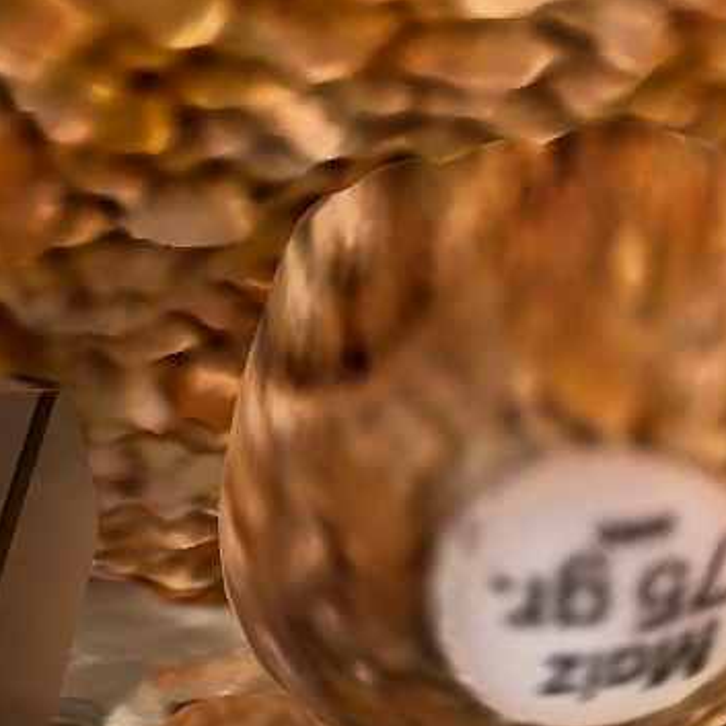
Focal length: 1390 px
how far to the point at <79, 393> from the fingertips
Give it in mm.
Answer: 48
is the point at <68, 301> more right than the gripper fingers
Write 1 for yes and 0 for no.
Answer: 0
